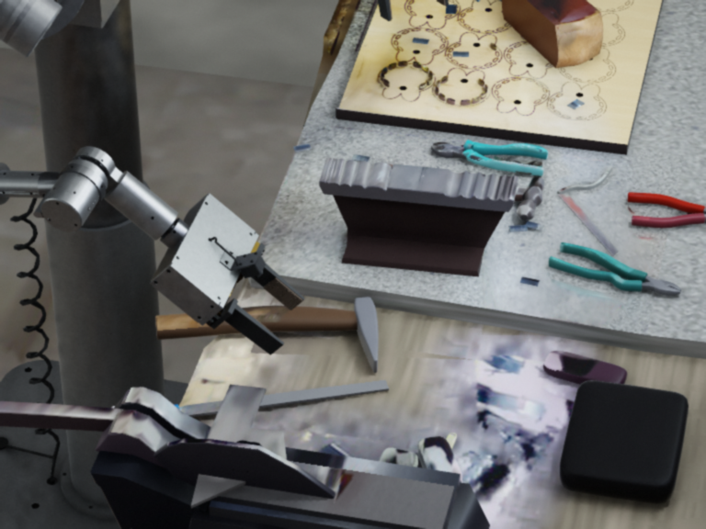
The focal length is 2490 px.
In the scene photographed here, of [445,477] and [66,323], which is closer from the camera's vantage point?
[445,477]

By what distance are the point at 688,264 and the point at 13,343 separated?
1770 millimetres

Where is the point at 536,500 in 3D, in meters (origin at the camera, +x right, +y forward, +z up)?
(0.218, 2.953, -0.280)

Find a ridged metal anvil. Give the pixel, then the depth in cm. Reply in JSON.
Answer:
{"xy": [427, 215], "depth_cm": 325.2}

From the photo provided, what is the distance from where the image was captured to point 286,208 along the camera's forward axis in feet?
11.035

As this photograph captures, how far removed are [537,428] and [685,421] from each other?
0.594 ft

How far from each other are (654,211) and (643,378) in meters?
0.315

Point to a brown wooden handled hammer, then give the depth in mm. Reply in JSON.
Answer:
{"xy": [281, 315], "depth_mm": 3188}

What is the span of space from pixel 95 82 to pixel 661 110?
2.640ft

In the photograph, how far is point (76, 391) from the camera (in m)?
3.747

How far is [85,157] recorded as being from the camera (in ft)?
9.666

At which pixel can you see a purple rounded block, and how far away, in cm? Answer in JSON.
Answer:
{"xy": [553, 365], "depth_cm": 312.1}

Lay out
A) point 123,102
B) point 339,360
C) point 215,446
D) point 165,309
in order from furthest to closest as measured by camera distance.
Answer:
point 165,309, point 123,102, point 339,360, point 215,446

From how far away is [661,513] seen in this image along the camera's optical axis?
9.626ft

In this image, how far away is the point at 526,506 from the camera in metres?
2.945

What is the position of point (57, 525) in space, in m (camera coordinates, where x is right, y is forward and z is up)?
(-0.459, 3.860, -0.406)

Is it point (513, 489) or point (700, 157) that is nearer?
point (513, 489)

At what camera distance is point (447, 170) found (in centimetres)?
323.8

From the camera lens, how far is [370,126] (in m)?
3.512

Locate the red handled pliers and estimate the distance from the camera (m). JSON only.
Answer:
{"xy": [687, 219], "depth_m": 3.319}

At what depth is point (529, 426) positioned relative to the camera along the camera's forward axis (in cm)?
305.6
